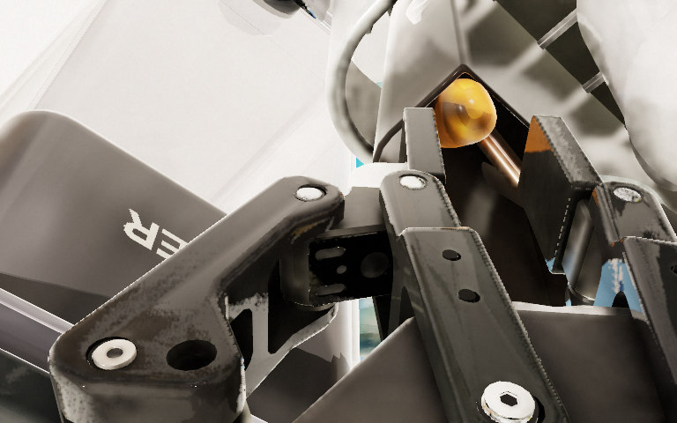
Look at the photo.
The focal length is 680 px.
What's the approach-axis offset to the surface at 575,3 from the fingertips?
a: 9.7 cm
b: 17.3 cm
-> b
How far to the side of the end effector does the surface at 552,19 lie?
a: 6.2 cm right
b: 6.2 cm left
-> a
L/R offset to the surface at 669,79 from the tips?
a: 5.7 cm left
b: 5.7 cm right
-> b
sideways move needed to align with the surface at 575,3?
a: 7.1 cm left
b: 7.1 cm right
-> b
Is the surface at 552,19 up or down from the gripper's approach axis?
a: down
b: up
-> a
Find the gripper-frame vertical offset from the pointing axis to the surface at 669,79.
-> 0.8 cm up
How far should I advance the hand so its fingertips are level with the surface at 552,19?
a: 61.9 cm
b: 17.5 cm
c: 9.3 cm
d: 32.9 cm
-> b
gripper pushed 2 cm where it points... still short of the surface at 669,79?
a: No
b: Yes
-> b
